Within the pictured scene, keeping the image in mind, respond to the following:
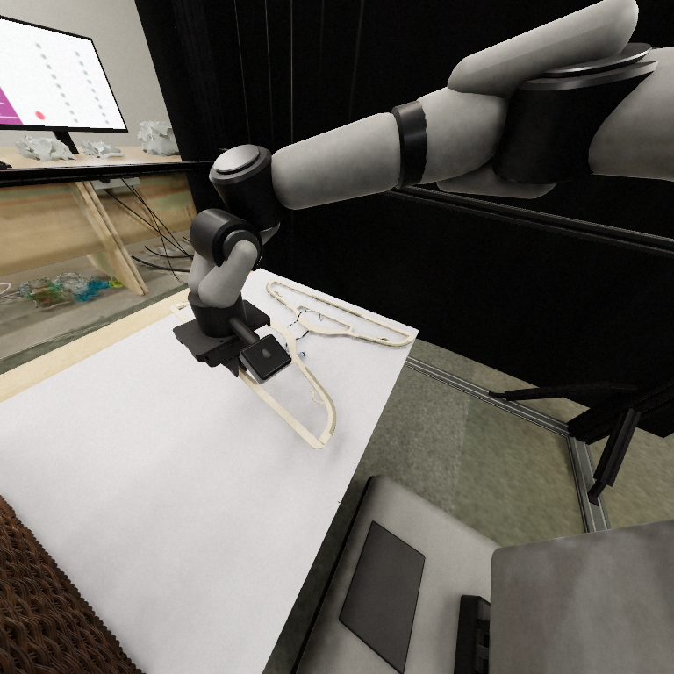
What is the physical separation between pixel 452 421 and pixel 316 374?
0.955 metres

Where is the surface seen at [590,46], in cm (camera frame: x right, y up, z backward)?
(16.9, 19.4, -15.2)

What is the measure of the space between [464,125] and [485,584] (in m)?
0.912

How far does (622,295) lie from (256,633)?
4.979 feet

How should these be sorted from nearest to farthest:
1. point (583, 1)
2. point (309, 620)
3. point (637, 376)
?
1. point (309, 620)
2. point (583, 1)
3. point (637, 376)

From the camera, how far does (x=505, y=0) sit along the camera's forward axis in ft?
2.361

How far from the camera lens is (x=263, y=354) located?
0.249 m

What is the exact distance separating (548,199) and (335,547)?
4.945 feet

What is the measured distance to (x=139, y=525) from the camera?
0.857ft

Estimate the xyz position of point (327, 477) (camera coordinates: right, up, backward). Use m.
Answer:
(-0.013, -0.193, -0.313)

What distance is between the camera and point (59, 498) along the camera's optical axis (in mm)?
272

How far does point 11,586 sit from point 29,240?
5.824 feet

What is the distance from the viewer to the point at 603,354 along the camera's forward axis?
43.27 inches

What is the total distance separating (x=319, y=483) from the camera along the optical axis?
0.308 meters

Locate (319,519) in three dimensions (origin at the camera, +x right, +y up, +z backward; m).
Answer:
(-0.022, -0.224, -0.280)

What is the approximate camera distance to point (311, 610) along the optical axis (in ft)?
2.100

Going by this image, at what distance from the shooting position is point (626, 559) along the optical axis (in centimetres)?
18.6

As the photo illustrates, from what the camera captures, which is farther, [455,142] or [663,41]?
[663,41]

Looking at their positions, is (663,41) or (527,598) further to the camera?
(663,41)

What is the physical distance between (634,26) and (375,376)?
1.394 ft

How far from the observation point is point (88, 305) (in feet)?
4.788

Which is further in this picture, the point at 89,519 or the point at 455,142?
the point at 89,519

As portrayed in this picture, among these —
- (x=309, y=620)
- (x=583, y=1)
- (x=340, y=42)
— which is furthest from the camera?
(x=340, y=42)
